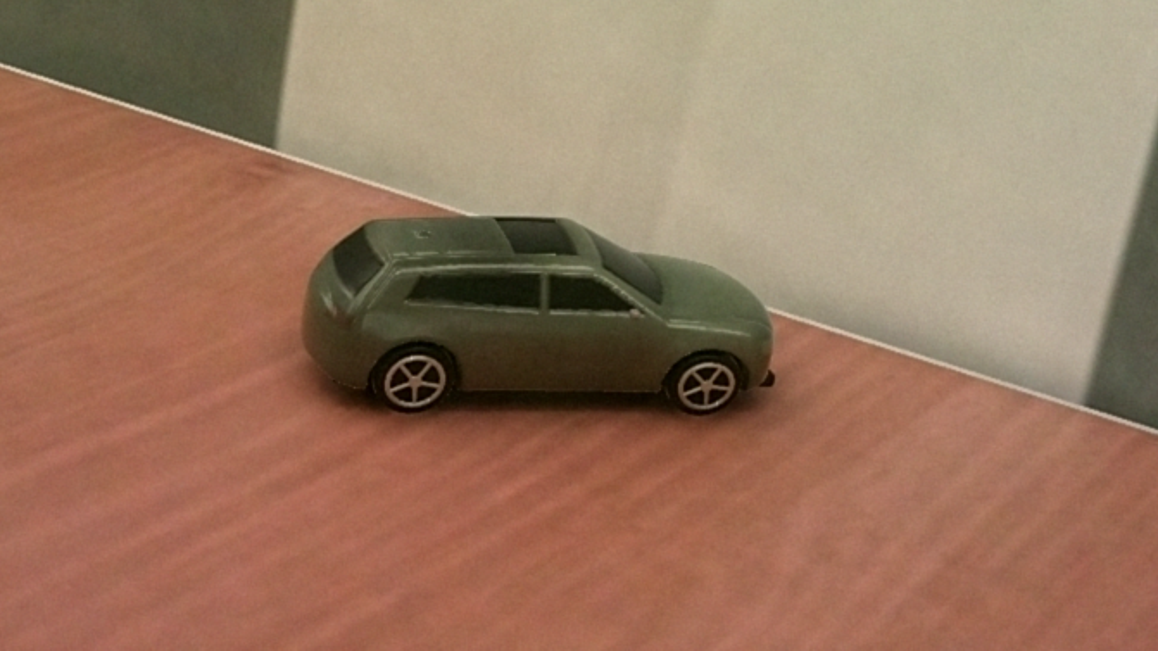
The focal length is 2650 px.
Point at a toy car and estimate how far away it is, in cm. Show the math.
Pixel: (437, 322)
Edges: (300, 314), (769, 316)
Apparent size = √((769 - 300)² + (316 - 314)²) = 469 px
Physical size ≈ 6.7 cm
Depth = focal length · physical size / apparent size = 2650 · 6.7 / 469 = 37.9 cm
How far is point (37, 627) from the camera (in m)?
0.301
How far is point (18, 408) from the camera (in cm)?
35.8
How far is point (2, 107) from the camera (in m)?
0.484
